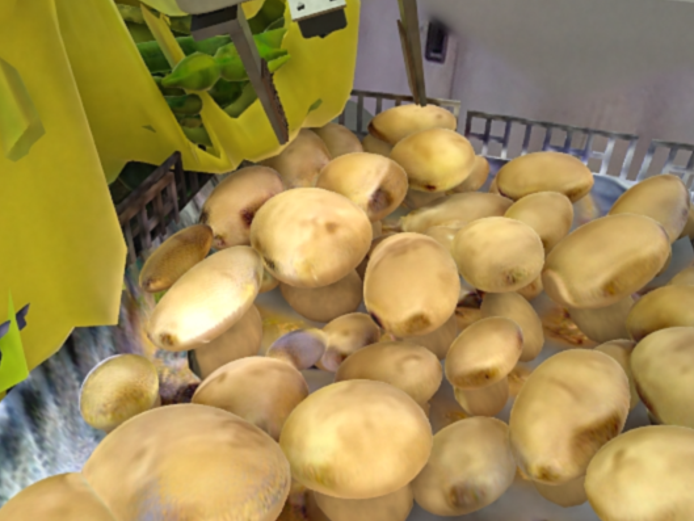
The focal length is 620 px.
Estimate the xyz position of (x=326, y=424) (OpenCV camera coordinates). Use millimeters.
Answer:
(-11, 88, 331)

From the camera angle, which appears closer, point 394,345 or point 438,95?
point 394,345

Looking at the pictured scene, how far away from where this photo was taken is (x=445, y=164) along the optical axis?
581 mm

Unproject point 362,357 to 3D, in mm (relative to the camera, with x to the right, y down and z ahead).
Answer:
(10, 64, 406)

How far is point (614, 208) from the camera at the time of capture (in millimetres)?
568

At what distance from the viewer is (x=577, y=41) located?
1393mm

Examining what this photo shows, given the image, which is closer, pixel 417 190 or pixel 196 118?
pixel 196 118

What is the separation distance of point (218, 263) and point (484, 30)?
1207 millimetres

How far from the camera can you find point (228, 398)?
372 mm

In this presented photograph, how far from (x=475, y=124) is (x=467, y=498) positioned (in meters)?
1.370

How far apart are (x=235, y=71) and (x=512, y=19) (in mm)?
1071

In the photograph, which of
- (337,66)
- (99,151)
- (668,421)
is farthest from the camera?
(337,66)

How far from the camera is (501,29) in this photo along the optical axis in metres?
1.420

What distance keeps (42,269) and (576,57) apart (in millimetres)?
1355

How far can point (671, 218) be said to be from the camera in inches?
20.93

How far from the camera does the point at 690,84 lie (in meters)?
1.392

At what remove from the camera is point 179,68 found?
47.9 cm
